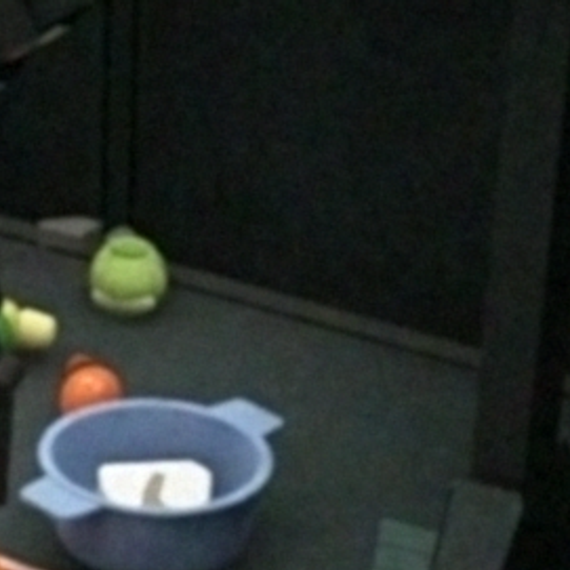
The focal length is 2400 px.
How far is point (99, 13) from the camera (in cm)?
144.6
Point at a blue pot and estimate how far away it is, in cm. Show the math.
Position in the image: (70, 444)
Opposite edges: (21, 491), (258, 491)
Size in the image = 258 - 21 = 237 px
Physical size ≈ 11.4 cm
Distance = focal length * physical size / size in the image = 2400 * 11.4 / 237 = 115.4 cm
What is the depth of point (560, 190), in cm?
82.2
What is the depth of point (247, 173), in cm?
150.6
